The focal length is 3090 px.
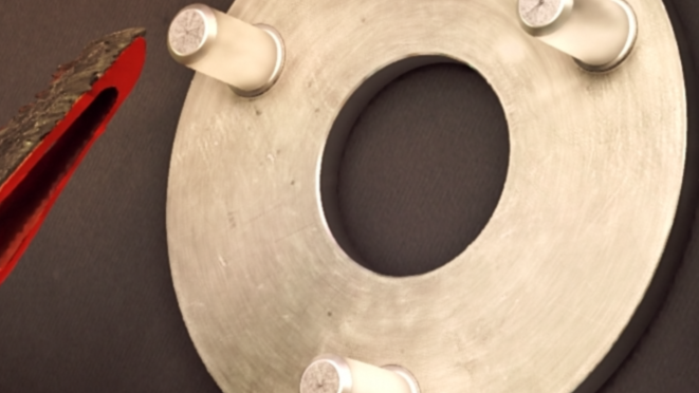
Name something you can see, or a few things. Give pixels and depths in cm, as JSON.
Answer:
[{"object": "silver carrier plate", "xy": [475, 373], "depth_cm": 66.0}]

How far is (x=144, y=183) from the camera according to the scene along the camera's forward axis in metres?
0.735

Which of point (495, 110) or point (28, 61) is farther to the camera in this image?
point (28, 61)

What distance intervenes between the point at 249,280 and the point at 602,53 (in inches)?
4.05

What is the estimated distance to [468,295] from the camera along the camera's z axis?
0.665m

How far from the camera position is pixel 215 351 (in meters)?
0.701

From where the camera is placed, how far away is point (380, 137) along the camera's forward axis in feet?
2.290

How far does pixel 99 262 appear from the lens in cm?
73.8

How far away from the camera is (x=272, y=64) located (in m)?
0.707

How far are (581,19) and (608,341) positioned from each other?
0.067 metres

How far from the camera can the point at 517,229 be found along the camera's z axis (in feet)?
2.170

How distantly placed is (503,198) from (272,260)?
62 millimetres

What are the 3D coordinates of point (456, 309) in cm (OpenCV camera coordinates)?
(2.3, 2.4, 66.6)

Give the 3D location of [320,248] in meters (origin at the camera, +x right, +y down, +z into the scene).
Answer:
(-0.006, 0.012, 0.691)

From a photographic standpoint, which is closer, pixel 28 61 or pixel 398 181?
pixel 398 181

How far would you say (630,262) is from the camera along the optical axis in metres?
0.643

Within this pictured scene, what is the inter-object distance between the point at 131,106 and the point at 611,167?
0.142 metres

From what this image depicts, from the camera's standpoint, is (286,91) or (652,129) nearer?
(652,129)
